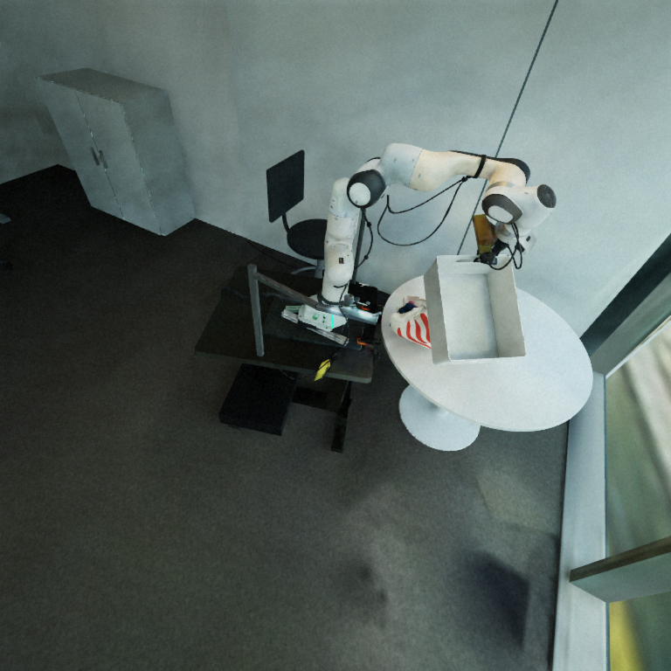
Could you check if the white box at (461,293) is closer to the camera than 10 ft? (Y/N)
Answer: Y.
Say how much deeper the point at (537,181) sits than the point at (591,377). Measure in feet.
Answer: 1.3 ft.
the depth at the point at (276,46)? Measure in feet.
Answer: 7.3 ft.
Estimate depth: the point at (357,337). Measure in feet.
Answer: 5.3 ft.
